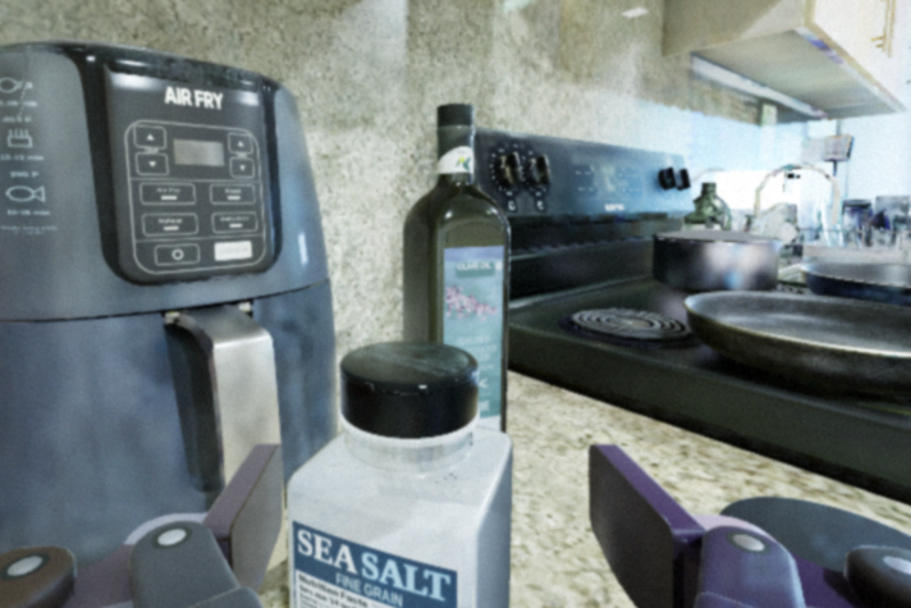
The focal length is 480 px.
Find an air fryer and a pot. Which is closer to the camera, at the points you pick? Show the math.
Air fryer: pixel (31, 136), depth: about 25.0 cm
Pot: pixel (756, 261), depth: about 86.4 cm
Comparison: 25.0 < 86.4
Closer to the camera: air fryer
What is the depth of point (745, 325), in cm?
63.3
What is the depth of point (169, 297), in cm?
27.2
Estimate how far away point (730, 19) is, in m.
1.09
